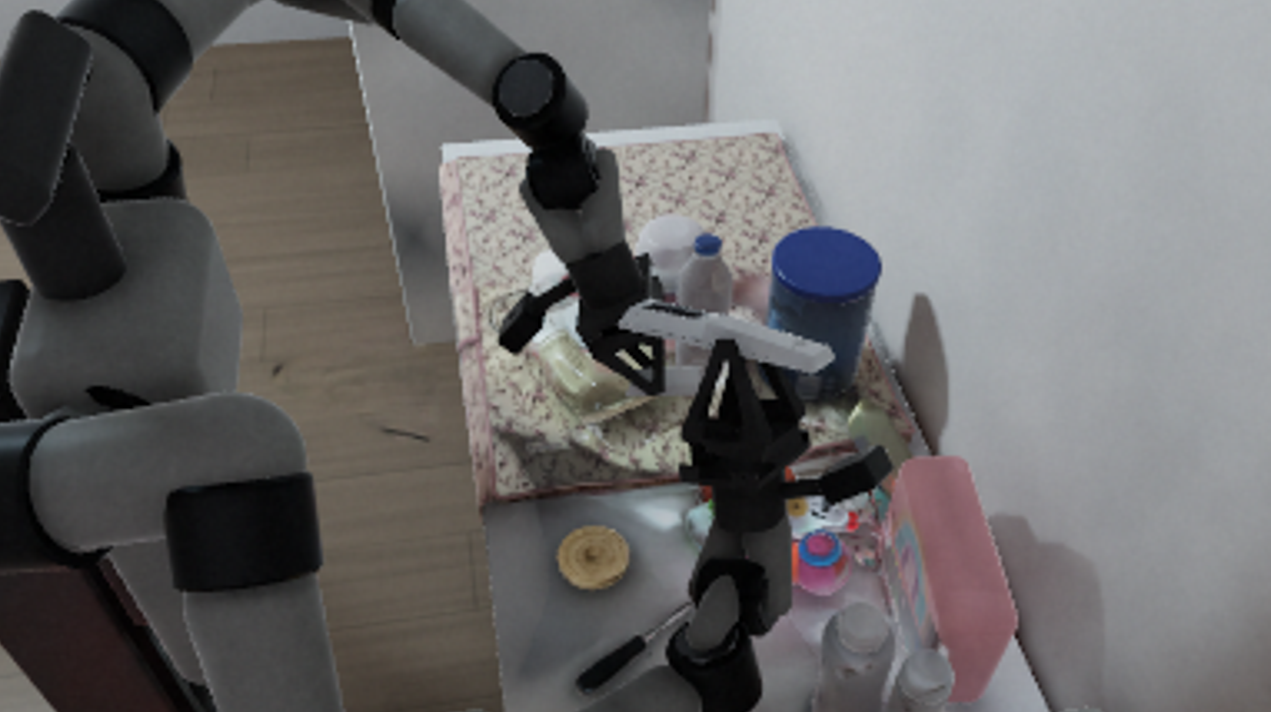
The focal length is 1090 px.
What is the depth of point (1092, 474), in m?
0.953
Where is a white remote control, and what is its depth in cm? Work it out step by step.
Pixel: (643, 321)
Edge pixels: (628, 311), (833, 359)
Apparent size = √((833 − 628)² + (359 − 311)²) = 211 px
Actual size ≈ 15.8 cm
Distance = focal length × actual size / apparent size = 1090 × 15.8 / 211 = 81.6 cm
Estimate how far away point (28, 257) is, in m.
0.698
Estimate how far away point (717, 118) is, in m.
2.183
